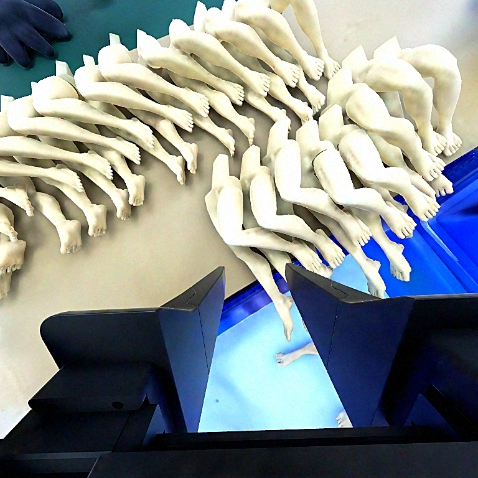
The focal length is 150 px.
Is the surface at (428,49) on the left or right of the gripper as seen in the photo?
=> right
Estimate how much forward motion is left before the fingertips draw level with the surface at (428,49).
=> about 0.105 metres
Tool frame: the surface at (265,73)'s up/down offset from the tool axis?
=> up 0.199 metres
Along the hand's own axes, what displacement gets it to the surface at (136,284)?
=> left 0.134 metres, down 0.053 metres and forward 0.063 metres
